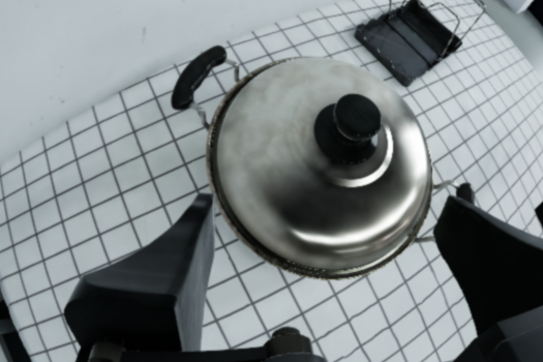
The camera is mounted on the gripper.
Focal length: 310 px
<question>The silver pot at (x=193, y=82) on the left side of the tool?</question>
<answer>yes</answer>
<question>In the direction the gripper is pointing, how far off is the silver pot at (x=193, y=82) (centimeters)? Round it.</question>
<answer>Close to 17 centimeters.</answer>
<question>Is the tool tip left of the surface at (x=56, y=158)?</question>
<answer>no</answer>
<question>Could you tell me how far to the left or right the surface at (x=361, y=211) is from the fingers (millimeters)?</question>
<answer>Estimate: 51 millimeters to the right.</answer>
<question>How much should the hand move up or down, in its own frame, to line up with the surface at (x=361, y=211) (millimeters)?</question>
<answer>The gripper's vertical error to the surface at (x=361, y=211), expressed in its own frame, is 54 millimeters down.</answer>
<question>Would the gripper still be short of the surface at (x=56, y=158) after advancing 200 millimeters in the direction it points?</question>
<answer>yes</answer>
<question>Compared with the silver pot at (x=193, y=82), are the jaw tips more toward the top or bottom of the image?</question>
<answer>The jaw tips are nearer the bottom of the image than the silver pot at (x=193, y=82).</answer>
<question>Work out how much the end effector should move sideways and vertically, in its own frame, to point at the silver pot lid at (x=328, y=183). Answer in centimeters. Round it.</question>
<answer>The gripper should go 3 centimeters to the right and 4 centimeters down.</answer>
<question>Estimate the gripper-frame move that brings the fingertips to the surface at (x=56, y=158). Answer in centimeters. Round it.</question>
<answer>In the tool frame, the offset from the fingertips to the surface at (x=56, y=158) is 31 centimeters to the left, 9 centimeters down and 27 centimeters forward.</answer>
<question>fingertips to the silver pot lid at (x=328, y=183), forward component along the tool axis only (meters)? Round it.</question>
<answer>0.10 meters from the fingertips.</answer>
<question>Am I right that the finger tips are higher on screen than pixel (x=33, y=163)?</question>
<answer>No.</answer>
